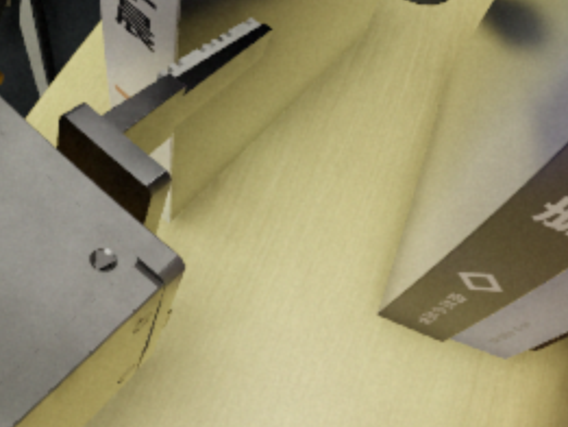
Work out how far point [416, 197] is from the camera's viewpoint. 12.3 inches.
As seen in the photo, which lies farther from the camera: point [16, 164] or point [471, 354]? Point [471, 354].
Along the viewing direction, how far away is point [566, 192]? 6.3 inches.
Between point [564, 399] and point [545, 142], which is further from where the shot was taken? Point [564, 399].
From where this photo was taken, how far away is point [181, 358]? 10.5 inches.
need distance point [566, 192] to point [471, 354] 6.0 inches.
